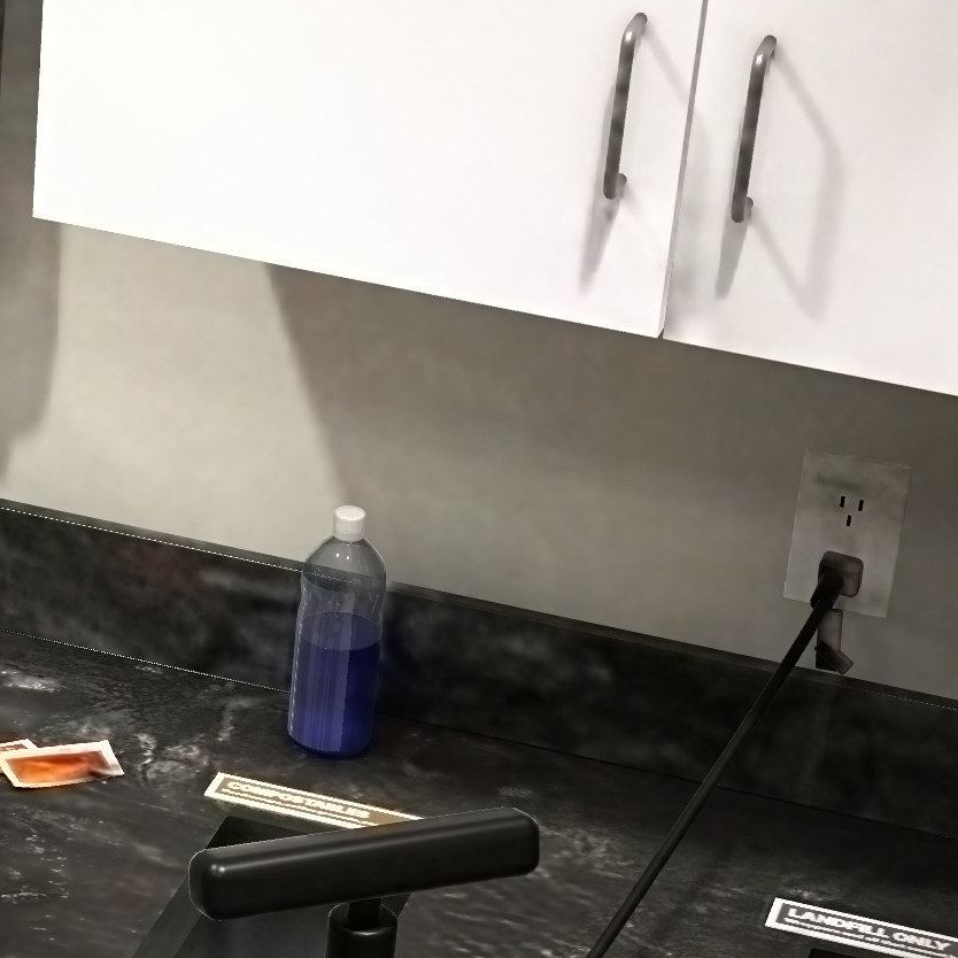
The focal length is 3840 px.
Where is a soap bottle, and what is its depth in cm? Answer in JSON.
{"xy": [340, 627], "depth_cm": 268.0}
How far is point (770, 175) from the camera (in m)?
2.200
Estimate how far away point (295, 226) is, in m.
2.301
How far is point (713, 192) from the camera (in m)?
2.214
